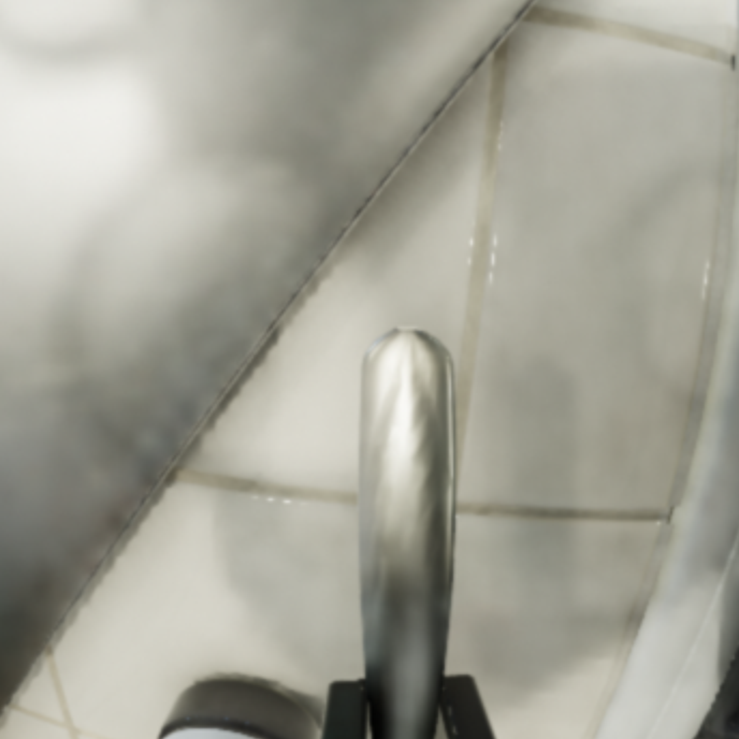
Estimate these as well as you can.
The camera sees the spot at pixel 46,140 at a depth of 8.7 centimetres.
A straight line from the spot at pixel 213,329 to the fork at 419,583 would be 5.7 centimetres long.
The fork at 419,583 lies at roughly 8.5 centimetres from the camera.
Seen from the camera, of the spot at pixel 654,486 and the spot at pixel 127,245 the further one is the spot at pixel 654,486.
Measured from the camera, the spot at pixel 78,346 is 10.2 centimetres away.
